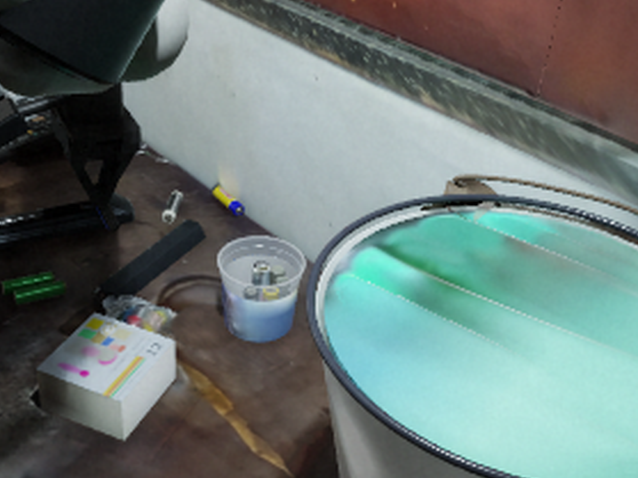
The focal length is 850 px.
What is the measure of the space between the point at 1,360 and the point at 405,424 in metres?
0.475

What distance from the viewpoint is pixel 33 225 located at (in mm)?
902

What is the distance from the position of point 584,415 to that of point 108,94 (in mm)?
538

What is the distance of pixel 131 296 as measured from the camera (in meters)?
0.830

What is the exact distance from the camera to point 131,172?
1.046 meters

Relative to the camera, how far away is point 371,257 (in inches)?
20.17

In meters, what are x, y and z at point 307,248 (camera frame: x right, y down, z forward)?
(-0.013, 0.010, 0.918)

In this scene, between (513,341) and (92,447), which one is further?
(92,447)

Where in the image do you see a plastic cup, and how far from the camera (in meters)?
(270, 307), 0.775 meters

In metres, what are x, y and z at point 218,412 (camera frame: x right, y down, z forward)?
(-0.086, 0.147, 0.722)

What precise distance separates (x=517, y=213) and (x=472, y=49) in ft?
0.530

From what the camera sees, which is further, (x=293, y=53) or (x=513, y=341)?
(x=293, y=53)

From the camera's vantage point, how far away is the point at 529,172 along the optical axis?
0.666 metres

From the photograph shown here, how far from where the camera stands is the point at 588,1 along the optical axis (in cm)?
58.3

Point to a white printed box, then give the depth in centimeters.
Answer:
(108, 369), 69.1 centimeters

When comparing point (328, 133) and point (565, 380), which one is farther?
point (328, 133)

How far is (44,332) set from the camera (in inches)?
31.00

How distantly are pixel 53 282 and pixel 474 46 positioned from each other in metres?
0.458

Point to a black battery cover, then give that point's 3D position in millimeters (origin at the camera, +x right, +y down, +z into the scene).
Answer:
(147,266), at (-175, 28, 866)

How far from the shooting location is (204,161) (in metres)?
1.017
